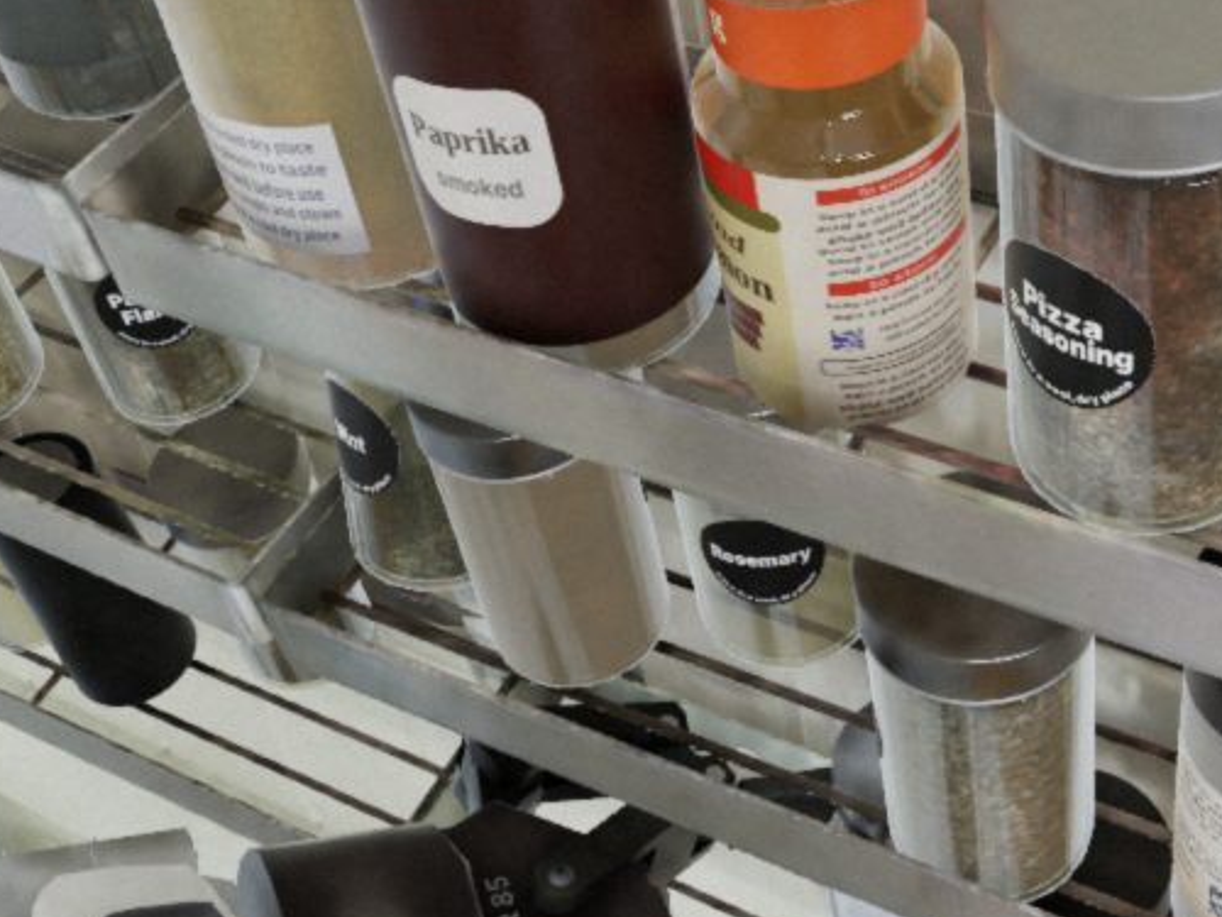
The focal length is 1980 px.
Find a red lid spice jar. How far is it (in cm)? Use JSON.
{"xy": [849, 216], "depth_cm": 30.5}
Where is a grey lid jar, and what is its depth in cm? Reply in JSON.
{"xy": [1127, 30], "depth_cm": 25.8}
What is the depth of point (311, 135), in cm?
34.7
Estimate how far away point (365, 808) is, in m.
0.593
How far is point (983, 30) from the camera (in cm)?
35.4
